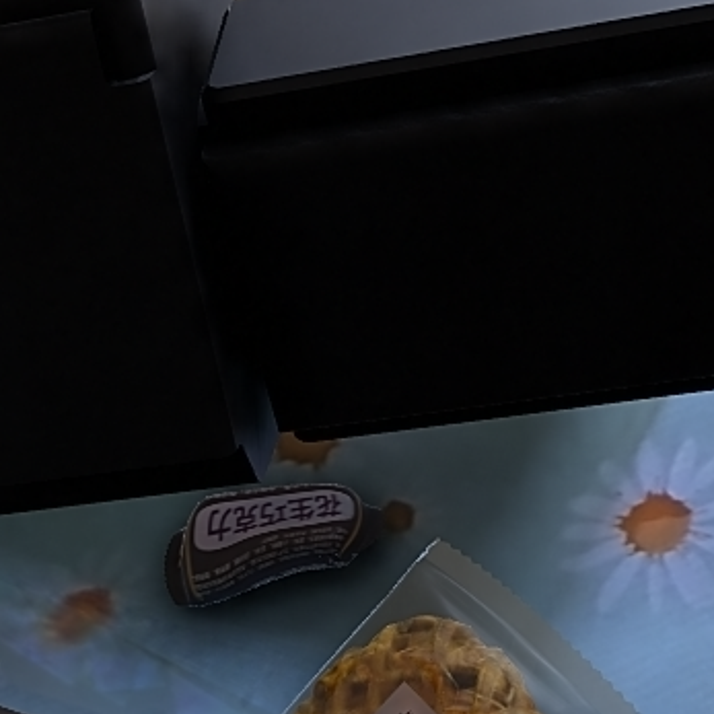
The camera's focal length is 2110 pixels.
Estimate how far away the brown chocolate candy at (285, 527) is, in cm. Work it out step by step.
Physical size ≈ 7.6 cm
Opposite edges: (164, 563), (368, 504)
Size in the image = sqrt((368 - 164)^2 + (563 - 504)^2) = 212 px
Depth = focal length * physical size / size in the image = 2110 * 7.6 / 212 = 75.6 cm
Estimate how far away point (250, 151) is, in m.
0.375
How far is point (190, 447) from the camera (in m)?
0.392
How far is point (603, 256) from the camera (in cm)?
37.8
